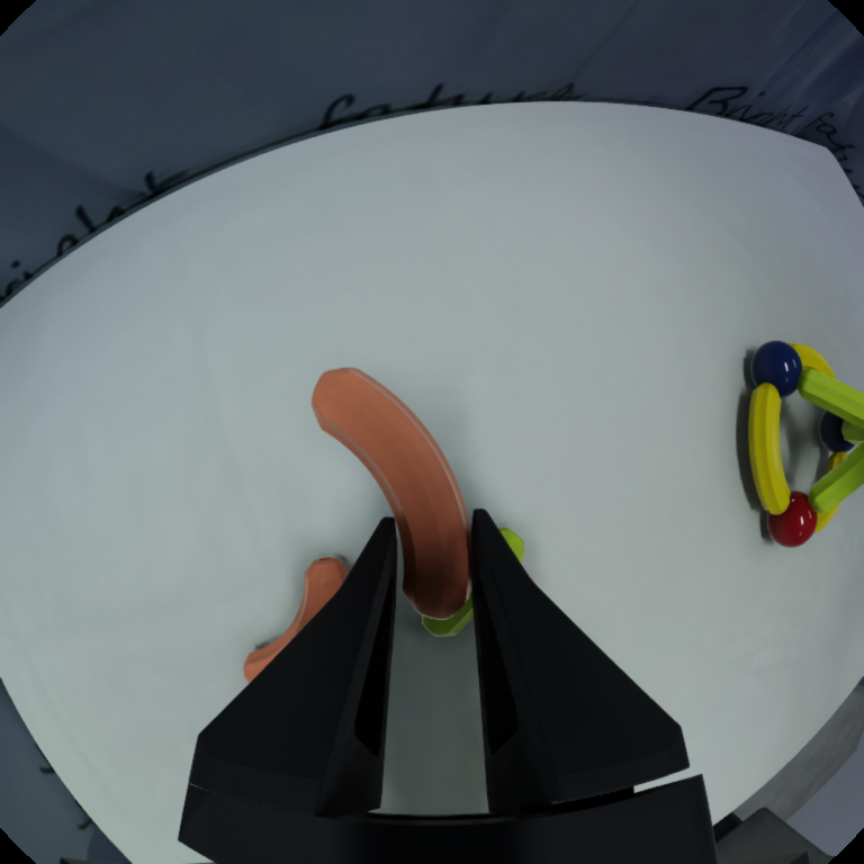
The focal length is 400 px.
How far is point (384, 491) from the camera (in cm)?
10.7
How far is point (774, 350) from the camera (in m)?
0.17
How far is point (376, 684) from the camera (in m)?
0.09
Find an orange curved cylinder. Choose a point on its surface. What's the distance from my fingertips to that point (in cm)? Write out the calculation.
Where the fingertips would meet: pixel (433, 527), depth ≈ 11.0 cm
Orange curved cylinder: pixel (434, 542), depth ≈ 9.9 cm
Ahead = object depth − fingertip depth = 9.9 − 11.0 = -1.1 cm
Right of the fingertips ≈ 0.0 cm
Down from the fingertips ≈ 0.2 cm
Straight-line distance = √(ahead² + right² + down²) = √((-1.1)² + 0.0² + 0.2²) = 1.1 cm
